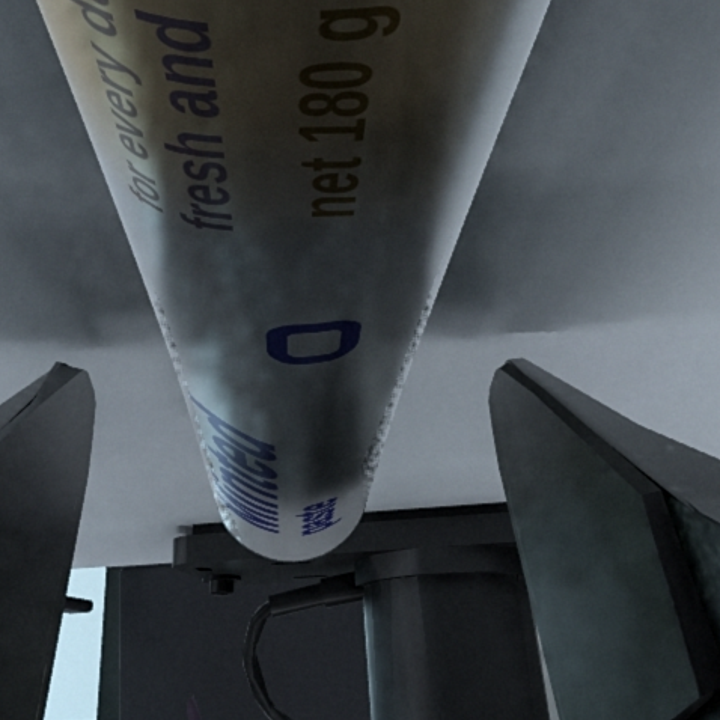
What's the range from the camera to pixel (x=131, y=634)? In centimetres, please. I'd say 138.0 centimetres.
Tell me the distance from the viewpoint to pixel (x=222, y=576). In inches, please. Maybe 13.0 inches.
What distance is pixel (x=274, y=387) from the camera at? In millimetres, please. It's roughly 93 millimetres from the lens.
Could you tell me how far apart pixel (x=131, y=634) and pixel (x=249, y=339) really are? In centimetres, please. I get 142.2 centimetres.
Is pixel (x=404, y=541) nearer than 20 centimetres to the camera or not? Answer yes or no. No.
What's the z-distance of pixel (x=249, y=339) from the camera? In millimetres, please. Depth: 84 millimetres.
